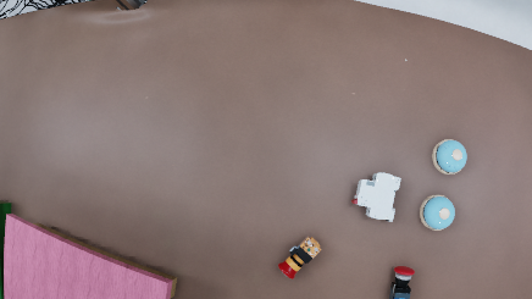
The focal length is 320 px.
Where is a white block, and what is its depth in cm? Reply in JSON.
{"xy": [378, 194], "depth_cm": 53.4}
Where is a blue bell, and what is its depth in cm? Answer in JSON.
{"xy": [434, 208], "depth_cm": 52.6}
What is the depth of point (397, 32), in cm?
56.9
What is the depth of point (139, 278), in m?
0.493
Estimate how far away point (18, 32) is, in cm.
62.0
